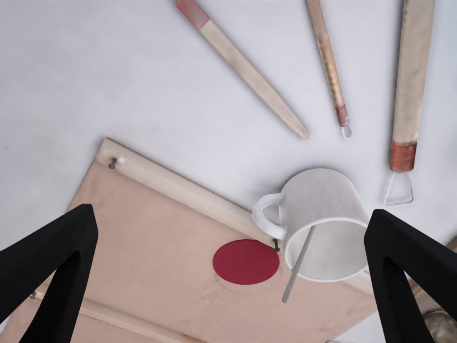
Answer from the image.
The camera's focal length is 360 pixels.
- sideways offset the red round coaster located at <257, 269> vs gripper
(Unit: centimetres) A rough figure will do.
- 4 cm to the right.
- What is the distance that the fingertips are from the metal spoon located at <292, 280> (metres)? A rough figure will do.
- 0.26 m.
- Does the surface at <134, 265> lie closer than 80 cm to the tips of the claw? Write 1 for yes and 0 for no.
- 1
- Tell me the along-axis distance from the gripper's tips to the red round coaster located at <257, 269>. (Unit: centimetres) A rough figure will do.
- 23 cm.
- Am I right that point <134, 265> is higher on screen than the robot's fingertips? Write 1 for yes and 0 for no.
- 0.
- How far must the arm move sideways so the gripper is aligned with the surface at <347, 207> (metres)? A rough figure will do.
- 0.11 m to the right.
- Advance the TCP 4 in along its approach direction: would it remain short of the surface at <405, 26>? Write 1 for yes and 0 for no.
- 1
